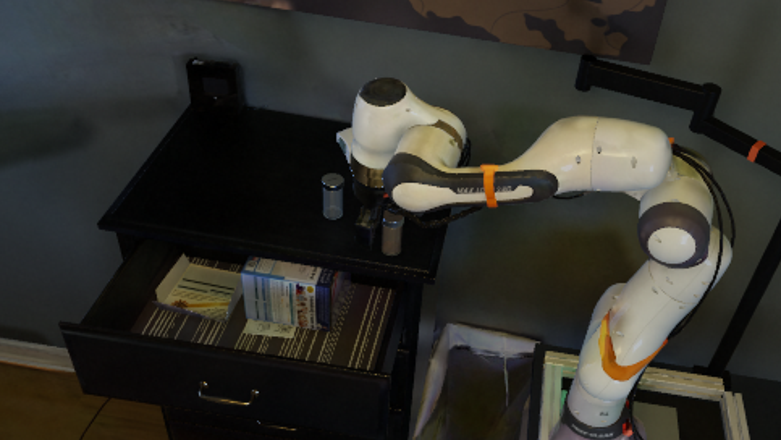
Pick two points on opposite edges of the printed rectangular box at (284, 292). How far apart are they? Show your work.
True size ~ 20.8 cm
Edge pixels: (242, 286), (342, 302)
Apparent size = sqrt((342 - 242)**2 + (302 - 286)**2) = 101 px
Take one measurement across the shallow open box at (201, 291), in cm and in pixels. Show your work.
True size ~ 17.0 cm
Edge pixels: (163, 278), (235, 303)
Apparent size = sqrt((235 - 163)**2 + (303 - 278)**2) = 76 px
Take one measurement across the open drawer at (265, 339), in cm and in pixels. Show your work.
True size ~ 57.3 cm
Edge pixels: (87, 312), (394, 360)
Apparent size = sqrt((394 - 87)**2 + (360 - 312)**2) = 311 px
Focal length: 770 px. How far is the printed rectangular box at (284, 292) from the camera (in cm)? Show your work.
Depth = focal length * true size / apparent size = 770 * 20.8 / 101 = 158.6 cm
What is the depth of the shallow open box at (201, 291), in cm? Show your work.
Depth = focal length * true size / apparent size = 770 * 17.0 / 76 = 172.2 cm
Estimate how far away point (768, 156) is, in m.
1.492
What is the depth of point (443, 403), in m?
2.498
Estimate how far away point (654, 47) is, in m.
1.663
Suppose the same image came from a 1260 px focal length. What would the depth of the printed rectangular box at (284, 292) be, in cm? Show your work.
Depth = focal length * true size / apparent size = 1260 * 20.8 / 101 = 259.5 cm
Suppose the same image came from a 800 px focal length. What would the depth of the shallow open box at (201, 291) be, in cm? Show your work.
Depth = focal length * true size / apparent size = 800 * 17.0 / 76 = 178.9 cm
